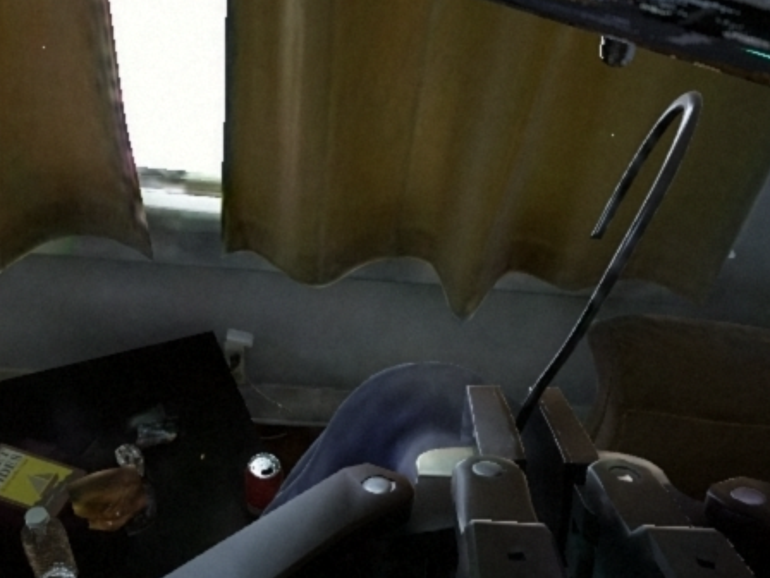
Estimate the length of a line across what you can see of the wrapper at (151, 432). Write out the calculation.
Physical size ≈ 7.6 cm
Opposite edges: (137, 435), (178, 428)
Apparent size = √((178 - 137)² + (435 - 428)²) = 42 px
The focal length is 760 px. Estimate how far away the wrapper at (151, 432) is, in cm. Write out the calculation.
Depth = focal length × physical size / apparent size = 760 × 7.6 / 42 = 137.5 cm
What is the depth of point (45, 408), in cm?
152.2
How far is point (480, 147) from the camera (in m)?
1.276
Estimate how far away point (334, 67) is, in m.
1.142
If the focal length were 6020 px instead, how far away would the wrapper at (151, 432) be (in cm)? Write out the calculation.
Depth = focal length × physical size / apparent size = 6020 × 7.6 / 42 = 1089.3 cm
